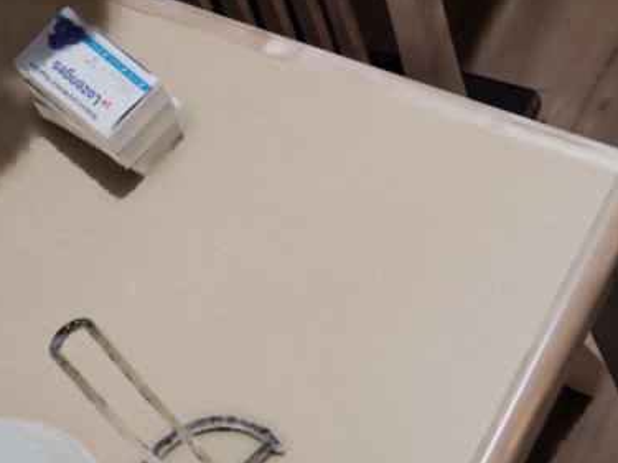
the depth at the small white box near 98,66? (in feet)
Around 7.4 feet
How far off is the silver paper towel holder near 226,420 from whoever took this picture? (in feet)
Around 7.1 feet
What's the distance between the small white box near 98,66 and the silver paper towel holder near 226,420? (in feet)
Around 1.0 feet
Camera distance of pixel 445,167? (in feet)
Around 7.3 feet
